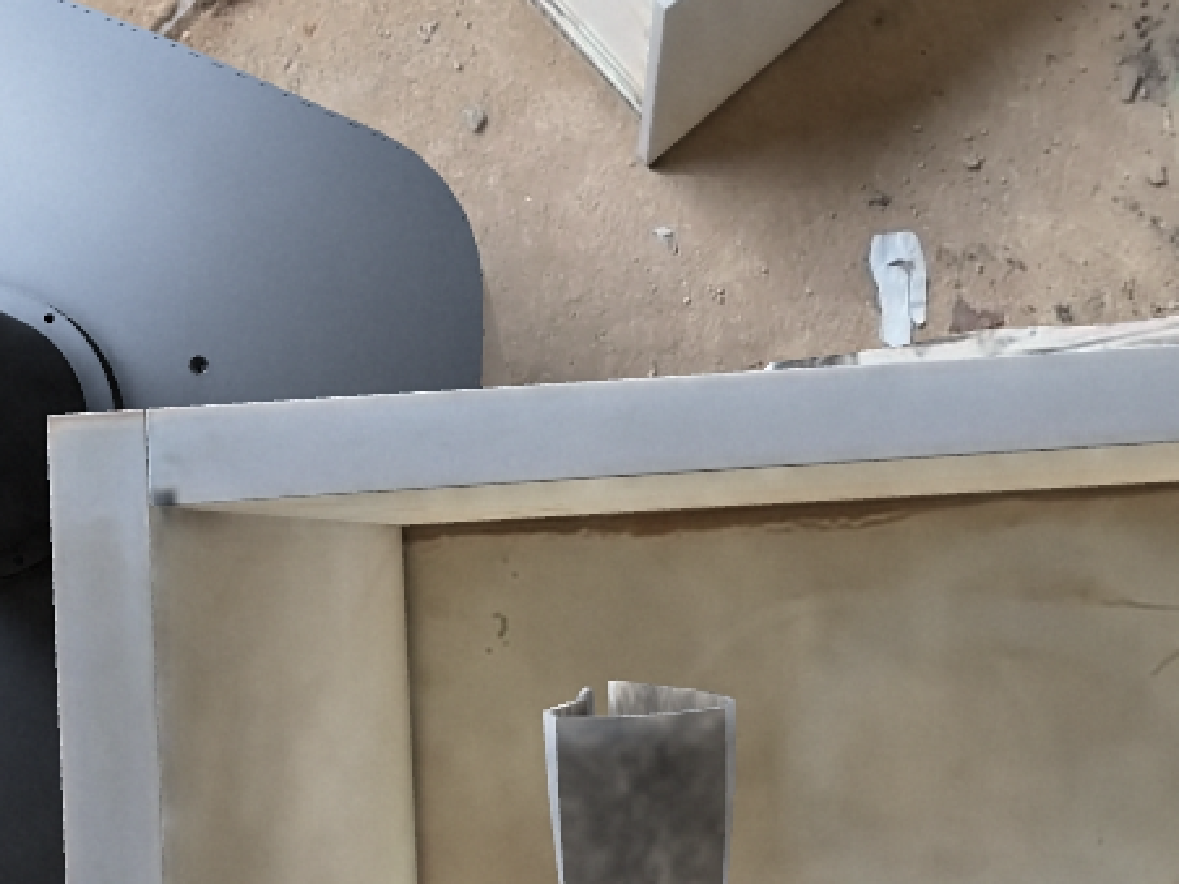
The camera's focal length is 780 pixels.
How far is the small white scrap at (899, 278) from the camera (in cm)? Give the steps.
True size ≈ 12.7 cm
Edges: (891, 232), (910, 337)
Apparent size = √((910 - 891)² + (337 - 232)²) = 107 px
Depth = focal length · true size / apparent size = 780 · 12.7 / 107 = 92.6 cm
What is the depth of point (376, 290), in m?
0.51
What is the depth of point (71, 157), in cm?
51.4
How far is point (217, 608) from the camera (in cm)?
16.8
